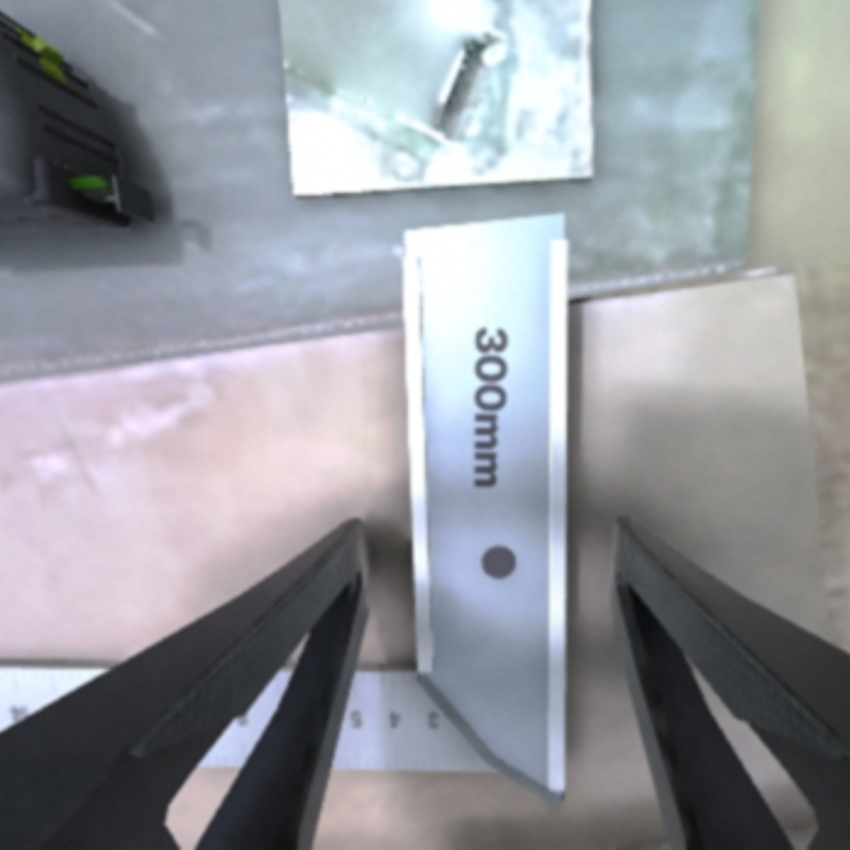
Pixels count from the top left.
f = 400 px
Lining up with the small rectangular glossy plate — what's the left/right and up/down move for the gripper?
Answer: left by 1.2 cm and up by 10.7 cm
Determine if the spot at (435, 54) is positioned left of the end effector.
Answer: yes
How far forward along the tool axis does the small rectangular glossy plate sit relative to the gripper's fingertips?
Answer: about 8.2 cm
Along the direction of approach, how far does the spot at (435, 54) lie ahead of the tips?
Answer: about 8.7 cm
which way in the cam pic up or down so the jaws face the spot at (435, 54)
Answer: up
